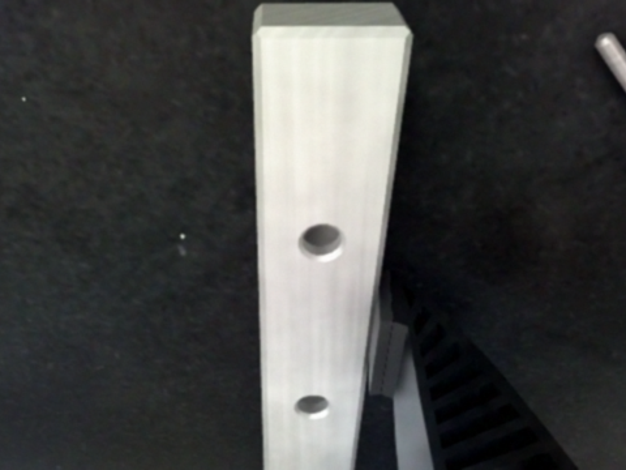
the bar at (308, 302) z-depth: 8.9cm
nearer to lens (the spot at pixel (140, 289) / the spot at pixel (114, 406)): the spot at pixel (140, 289)
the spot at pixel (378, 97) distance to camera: 7.0cm
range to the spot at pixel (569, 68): 10.7cm
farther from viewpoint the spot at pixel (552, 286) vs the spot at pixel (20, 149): the spot at pixel (552, 286)
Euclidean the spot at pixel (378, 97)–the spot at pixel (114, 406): 12.9cm
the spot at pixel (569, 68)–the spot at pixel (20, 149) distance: 10.3cm
